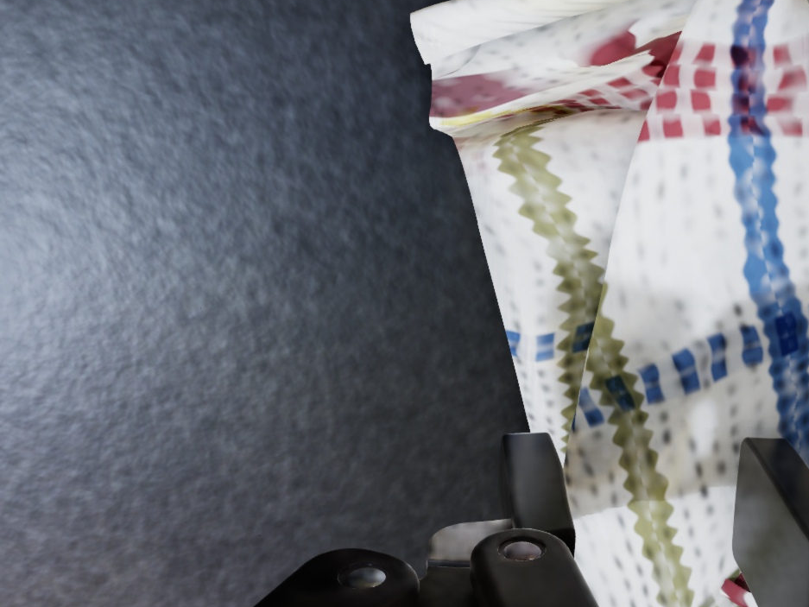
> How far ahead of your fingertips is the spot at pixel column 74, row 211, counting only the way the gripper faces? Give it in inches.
About 1.7 in.
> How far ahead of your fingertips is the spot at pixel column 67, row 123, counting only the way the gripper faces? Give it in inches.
About 1.8 in.
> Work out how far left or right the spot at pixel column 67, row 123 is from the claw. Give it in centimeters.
10.6 cm to the left.
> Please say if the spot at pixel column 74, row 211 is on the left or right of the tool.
Left.
